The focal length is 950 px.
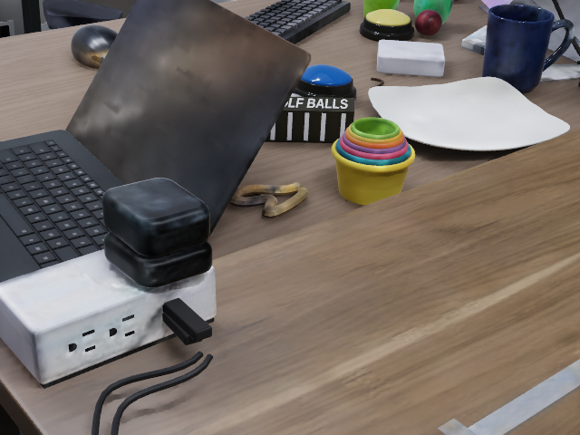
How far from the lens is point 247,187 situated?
0.992 metres

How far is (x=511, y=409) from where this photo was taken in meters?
0.632

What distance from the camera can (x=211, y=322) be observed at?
70.5cm

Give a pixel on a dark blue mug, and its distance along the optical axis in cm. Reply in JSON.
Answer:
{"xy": [508, 32], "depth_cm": 124.0}

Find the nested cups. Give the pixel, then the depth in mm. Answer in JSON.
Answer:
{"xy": [382, 169], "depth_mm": 953}

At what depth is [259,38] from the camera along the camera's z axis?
90.8 centimetres

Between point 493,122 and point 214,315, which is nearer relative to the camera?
point 214,315

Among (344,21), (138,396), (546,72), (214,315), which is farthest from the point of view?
(344,21)

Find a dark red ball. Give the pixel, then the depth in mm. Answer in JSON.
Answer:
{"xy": [423, 24], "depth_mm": 1468}

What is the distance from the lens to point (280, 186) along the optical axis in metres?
0.996

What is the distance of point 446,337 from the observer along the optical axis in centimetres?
70.1

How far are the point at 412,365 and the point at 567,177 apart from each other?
1.202 ft

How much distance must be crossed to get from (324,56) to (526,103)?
31.6cm

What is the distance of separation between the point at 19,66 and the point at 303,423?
33.72 inches

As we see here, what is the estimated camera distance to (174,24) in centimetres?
101.6

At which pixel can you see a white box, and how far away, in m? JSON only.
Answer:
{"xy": [401, 63], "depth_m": 1.327}

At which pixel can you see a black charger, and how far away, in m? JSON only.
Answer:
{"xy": [159, 229], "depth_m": 0.636}

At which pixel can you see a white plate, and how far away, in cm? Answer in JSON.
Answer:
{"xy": [463, 116], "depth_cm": 119.9}

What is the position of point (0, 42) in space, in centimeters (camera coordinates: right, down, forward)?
(-42.1, -25.5, 138.7)

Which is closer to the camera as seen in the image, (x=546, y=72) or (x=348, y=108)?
(x=348, y=108)

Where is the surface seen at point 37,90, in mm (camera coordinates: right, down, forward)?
(-325, -164, 1230)

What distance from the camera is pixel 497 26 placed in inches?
49.16

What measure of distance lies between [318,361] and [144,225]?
0.508 ft
